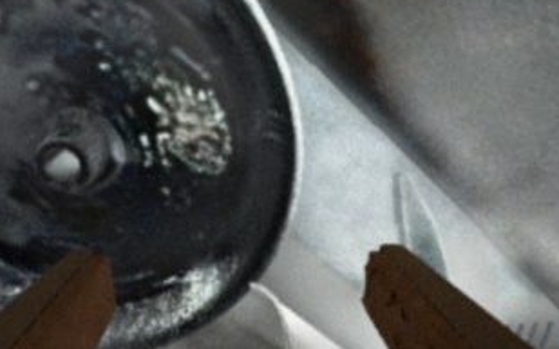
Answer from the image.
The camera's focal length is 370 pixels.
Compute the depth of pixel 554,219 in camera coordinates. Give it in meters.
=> Approximately 0.19 m
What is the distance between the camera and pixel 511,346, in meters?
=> Approximately 0.04 m
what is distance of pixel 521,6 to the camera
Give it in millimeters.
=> Approximately 126 mm
